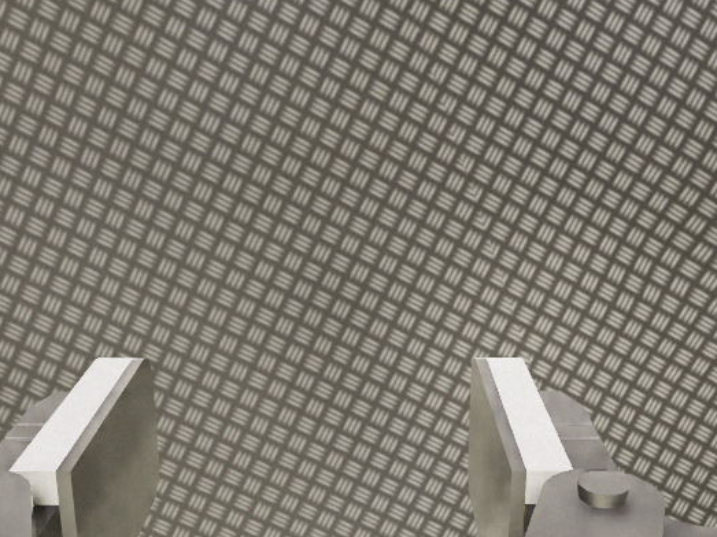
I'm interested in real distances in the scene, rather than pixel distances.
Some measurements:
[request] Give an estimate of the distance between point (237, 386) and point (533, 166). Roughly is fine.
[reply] ~15 cm
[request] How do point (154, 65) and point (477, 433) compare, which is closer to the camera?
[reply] point (477, 433)
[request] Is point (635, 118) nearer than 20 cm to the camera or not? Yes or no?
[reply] no
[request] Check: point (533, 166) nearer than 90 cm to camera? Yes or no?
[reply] yes
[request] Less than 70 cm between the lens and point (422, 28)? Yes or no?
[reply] yes
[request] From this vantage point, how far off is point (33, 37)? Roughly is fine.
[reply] ~37 cm
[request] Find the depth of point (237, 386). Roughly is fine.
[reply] ~40 cm
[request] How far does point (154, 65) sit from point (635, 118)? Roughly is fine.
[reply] ~19 cm
